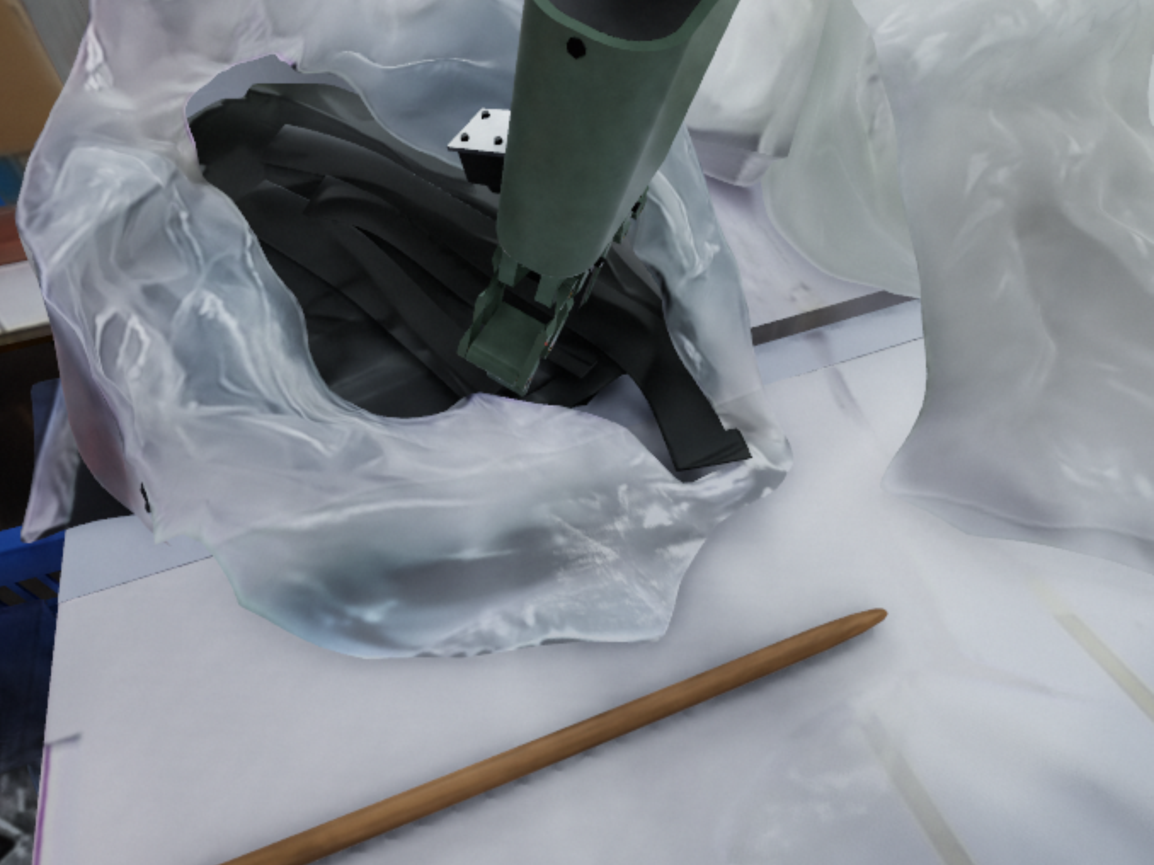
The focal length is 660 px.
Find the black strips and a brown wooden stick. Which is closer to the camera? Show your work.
Black strips: at (400, 302), depth ≈ 39.1 cm
Brown wooden stick: at (363, 823), depth ≈ 25.1 cm
Depths: 25.1 < 39.1
Answer: brown wooden stick
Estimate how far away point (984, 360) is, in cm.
27.1
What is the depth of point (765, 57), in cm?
41.6
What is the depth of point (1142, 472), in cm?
29.0
